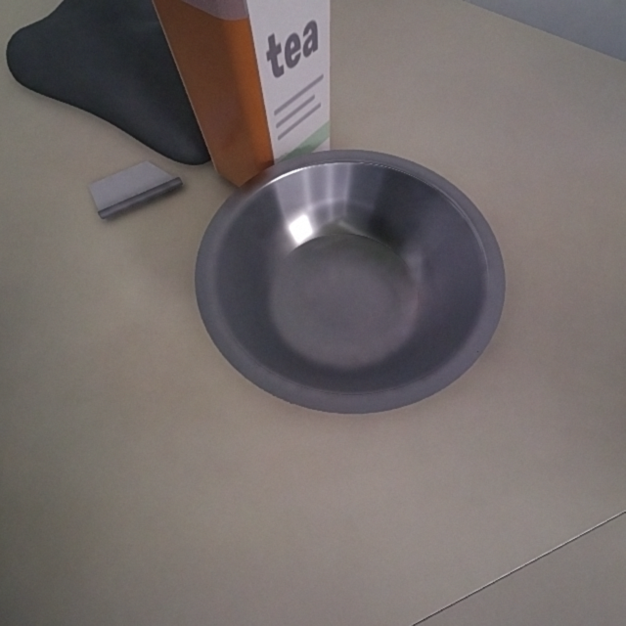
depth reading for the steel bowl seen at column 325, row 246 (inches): 9.9
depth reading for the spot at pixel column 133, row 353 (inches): 8.9
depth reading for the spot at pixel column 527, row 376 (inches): 8.3
